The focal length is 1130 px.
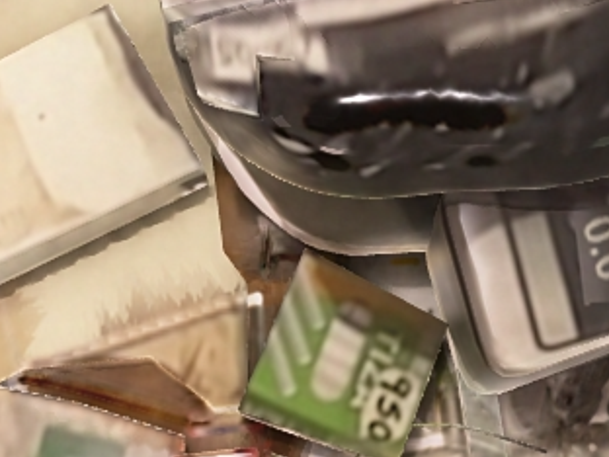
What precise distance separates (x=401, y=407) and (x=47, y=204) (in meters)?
0.167

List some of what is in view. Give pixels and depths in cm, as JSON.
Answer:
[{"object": "off-white box", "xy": [81, 108], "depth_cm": 47.9}, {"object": "small green box", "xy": [346, 379], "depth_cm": 46.0}]

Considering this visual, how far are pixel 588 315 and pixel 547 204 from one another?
43mm

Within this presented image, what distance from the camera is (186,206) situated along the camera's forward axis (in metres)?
0.497

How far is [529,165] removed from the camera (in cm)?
38.8

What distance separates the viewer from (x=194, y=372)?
0.480 metres

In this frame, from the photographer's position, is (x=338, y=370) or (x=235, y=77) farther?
(x=338, y=370)

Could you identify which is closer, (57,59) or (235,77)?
(235,77)

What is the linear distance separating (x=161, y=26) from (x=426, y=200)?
16.0cm

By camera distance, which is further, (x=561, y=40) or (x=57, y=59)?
(x=57, y=59)

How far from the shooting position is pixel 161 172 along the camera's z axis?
18.54 inches

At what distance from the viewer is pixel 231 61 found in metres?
0.403

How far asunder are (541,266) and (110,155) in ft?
0.605

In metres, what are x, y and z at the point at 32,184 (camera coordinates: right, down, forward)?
(-0.114, -0.018, 0.471)

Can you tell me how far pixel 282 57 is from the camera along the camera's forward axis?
15.64 inches

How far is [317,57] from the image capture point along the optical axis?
1.294 feet

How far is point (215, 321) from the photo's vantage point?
0.485m

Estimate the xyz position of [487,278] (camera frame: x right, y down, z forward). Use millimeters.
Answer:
(66, 18, 411)
